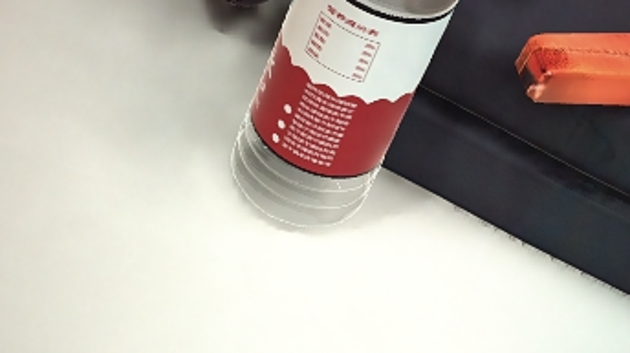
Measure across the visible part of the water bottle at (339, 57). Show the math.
Real span ≈ 6.1 cm
Edge pixels: (278, 33), (415, 89)
Span in the image = √((415 - 278)² + (89 - 33)²) = 148 px
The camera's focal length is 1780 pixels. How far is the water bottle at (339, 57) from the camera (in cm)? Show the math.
Depth = focal length · real span / span in the image = 1780 · 6.1 / 148 = 73.4 cm
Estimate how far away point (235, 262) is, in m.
0.76
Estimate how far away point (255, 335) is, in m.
0.73
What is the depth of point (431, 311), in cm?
77.8
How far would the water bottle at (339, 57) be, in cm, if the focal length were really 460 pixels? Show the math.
Depth = focal length · real span / span in the image = 460 · 6.1 / 148 = 19.0 cm
